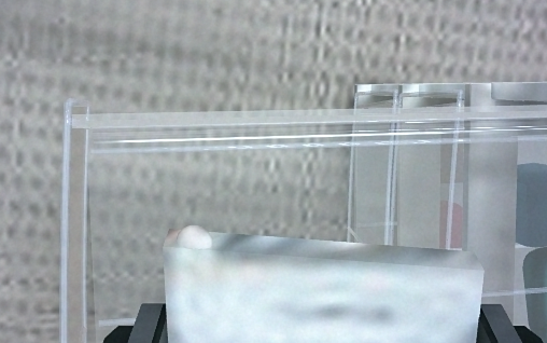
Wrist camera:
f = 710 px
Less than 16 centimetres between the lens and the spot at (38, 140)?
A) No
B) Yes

A

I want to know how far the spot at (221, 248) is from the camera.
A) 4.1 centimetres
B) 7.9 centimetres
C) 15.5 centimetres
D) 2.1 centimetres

C

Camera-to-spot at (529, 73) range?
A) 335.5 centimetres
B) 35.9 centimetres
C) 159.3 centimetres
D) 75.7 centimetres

B

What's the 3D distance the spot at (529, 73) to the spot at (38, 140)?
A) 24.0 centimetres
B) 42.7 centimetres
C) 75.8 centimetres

A

